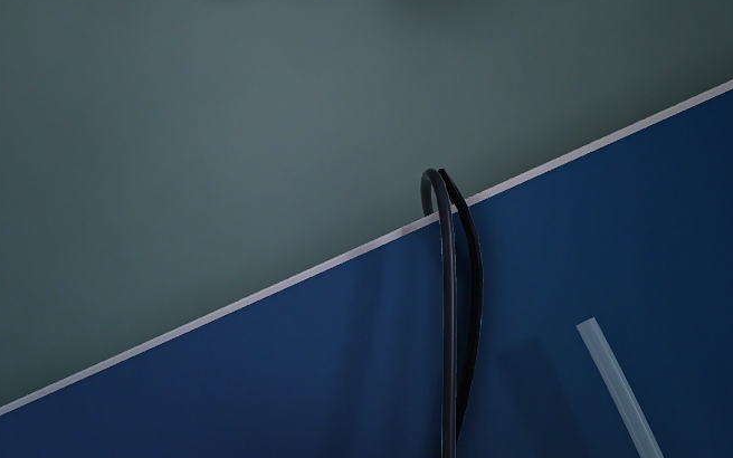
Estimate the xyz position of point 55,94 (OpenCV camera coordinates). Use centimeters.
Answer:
(-47.8, -20.7, 123.3)

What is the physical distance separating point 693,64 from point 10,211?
3.262 feet

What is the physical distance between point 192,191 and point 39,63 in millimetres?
338

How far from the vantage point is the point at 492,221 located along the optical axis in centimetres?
32.1

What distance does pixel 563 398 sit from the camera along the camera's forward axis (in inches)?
12.03

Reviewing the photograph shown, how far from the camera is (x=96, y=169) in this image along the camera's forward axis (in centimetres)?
119.9

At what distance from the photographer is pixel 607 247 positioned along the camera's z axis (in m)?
0.311

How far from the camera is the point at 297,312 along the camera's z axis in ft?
1.085

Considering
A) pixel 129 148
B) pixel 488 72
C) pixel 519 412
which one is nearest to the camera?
pixel 519 412

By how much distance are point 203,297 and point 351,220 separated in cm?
23.6

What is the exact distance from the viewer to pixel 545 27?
1.101 metres

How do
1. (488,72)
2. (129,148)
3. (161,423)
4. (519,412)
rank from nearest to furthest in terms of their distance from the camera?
(519,412) < (161,423) < (488,72) < (129,148)

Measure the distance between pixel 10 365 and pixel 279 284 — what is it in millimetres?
986

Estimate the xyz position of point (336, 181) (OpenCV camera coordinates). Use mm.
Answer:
(-41, -66, 1124)

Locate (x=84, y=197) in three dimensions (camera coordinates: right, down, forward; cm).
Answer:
(-42.0, -4.7, 119.5)

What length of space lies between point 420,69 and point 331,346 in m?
0.849

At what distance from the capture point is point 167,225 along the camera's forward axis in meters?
1.163

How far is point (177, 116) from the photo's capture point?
1.187 meters

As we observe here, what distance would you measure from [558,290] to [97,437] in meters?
0.200

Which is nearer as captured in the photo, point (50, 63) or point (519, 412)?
point (519, 412)

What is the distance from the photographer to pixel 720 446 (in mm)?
293

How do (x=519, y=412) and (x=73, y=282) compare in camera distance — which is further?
(x=73, y=282)

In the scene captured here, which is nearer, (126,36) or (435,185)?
(435,185)
